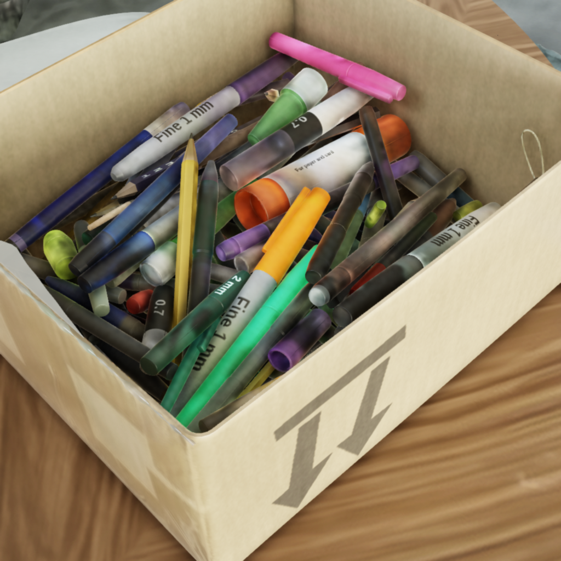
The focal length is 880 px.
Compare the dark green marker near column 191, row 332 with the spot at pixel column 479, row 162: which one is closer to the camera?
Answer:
dark green marker near column 191, row 332
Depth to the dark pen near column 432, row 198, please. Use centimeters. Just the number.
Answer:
42.1
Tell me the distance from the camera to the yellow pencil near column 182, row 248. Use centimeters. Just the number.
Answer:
39.3
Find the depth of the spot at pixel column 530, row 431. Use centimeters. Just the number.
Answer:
38.7
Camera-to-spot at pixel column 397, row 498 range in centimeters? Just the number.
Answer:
36.9
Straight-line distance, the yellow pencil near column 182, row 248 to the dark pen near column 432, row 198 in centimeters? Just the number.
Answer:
12.2
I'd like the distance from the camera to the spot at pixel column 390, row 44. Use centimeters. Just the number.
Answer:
44.6
